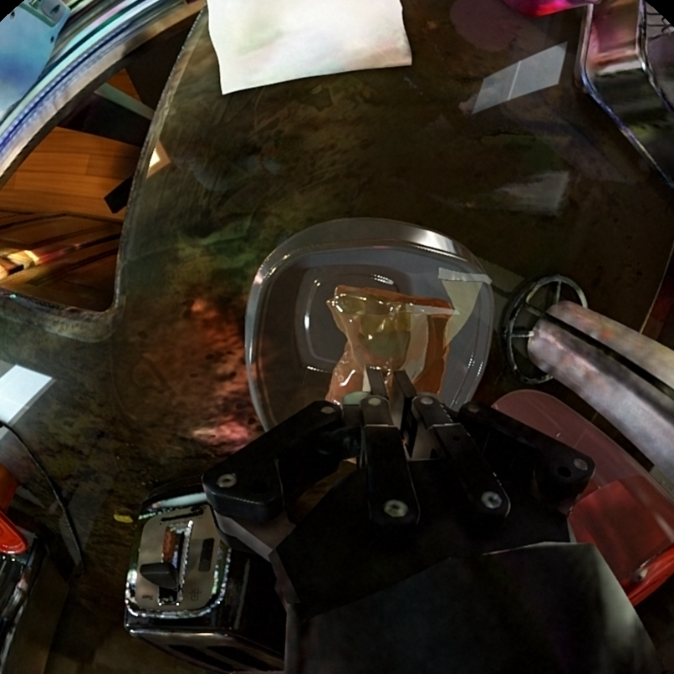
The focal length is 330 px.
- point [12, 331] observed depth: 0.24 meters
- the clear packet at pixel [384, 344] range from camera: 0.15 meters
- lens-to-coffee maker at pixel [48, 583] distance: 0.31 meters
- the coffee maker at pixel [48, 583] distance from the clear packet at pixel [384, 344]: 0.72 meters
